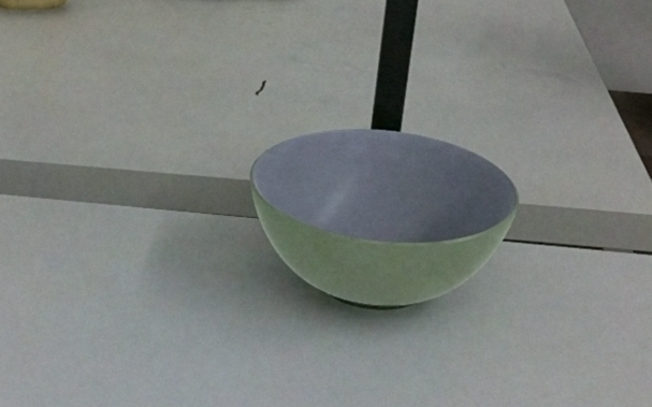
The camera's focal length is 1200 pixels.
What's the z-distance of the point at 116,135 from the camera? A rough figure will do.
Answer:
30 inches
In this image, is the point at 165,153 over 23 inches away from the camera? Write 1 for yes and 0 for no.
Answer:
1
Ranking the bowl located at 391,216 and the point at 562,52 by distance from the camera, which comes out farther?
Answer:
the point at 562,52
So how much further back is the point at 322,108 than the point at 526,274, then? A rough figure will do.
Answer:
8 inches
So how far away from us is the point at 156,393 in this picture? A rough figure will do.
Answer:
20 inches
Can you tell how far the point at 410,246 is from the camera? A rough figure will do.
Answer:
21 inches
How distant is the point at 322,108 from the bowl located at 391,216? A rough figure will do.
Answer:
8 inches
